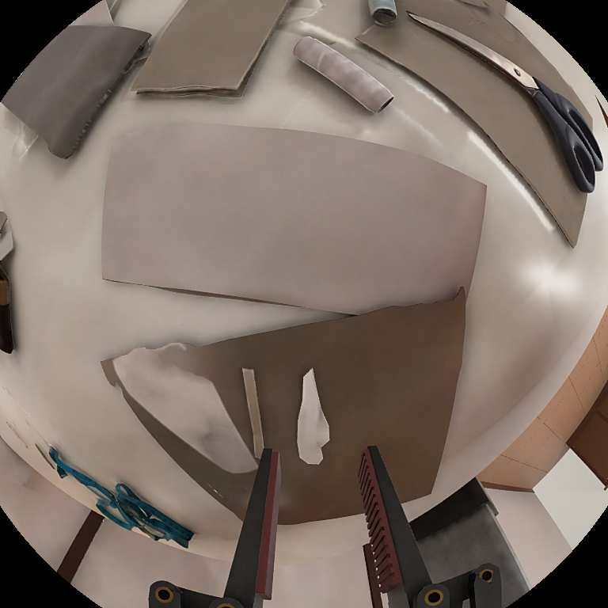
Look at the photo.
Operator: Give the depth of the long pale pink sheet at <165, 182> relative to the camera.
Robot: 10.5cm
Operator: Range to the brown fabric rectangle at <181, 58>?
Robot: 8.1cm
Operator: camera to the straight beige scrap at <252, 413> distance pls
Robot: 13.6cm
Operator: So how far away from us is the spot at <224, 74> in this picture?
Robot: 8.6cm
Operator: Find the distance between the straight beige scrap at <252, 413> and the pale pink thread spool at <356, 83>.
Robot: 18.3cm
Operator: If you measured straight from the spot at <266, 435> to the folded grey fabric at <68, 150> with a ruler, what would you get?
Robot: 23.0cm
